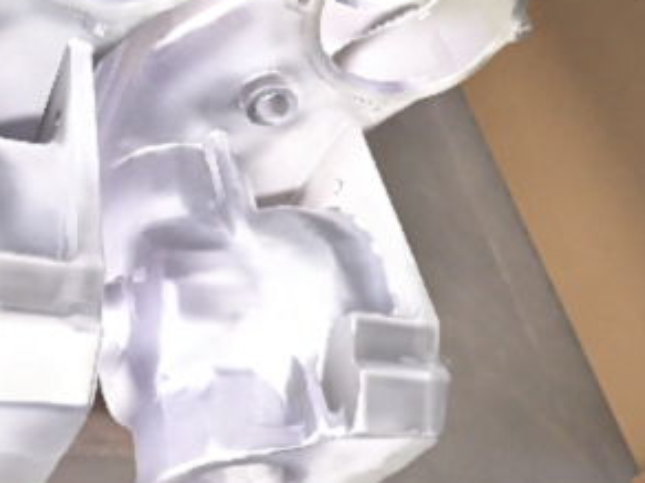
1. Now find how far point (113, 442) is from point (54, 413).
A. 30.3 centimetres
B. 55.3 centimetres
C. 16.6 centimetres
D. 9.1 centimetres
A
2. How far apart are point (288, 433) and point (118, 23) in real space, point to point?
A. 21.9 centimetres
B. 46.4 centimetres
A
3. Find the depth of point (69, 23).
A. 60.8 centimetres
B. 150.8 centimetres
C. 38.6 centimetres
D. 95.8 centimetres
C
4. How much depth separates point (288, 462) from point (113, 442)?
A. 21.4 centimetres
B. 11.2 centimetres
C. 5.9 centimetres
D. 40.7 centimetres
A
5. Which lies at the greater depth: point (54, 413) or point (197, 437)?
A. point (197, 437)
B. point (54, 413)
A
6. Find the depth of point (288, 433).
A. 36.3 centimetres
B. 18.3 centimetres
A
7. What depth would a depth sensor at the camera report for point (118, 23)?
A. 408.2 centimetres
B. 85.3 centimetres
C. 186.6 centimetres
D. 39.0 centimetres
D
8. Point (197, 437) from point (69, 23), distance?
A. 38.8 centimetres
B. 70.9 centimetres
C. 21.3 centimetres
C
